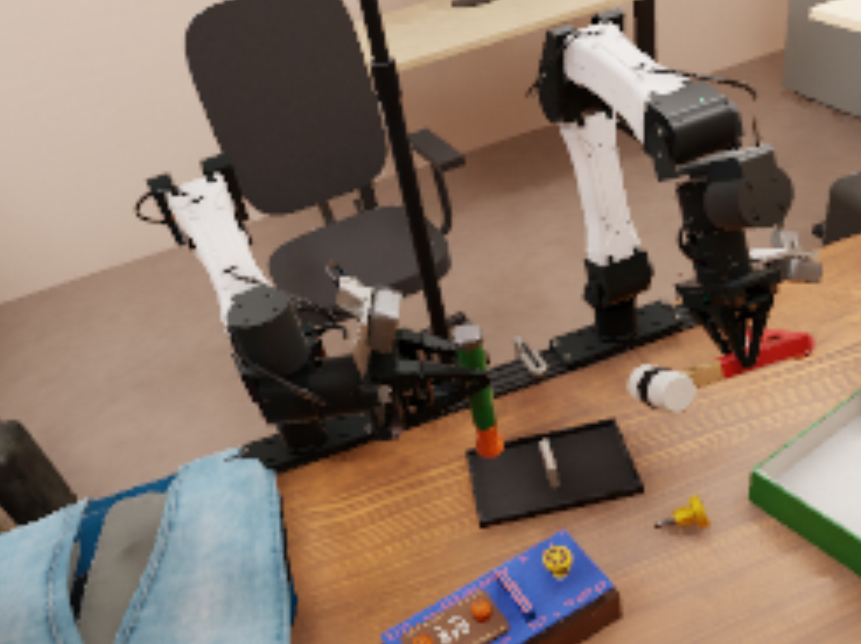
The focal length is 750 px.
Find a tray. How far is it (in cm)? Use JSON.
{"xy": [593, 449], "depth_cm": 100.4}
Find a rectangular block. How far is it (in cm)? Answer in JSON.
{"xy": [544, 600], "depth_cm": 77.9}
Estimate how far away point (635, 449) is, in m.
0.996
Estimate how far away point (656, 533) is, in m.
0.889
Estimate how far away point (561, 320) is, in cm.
249.8
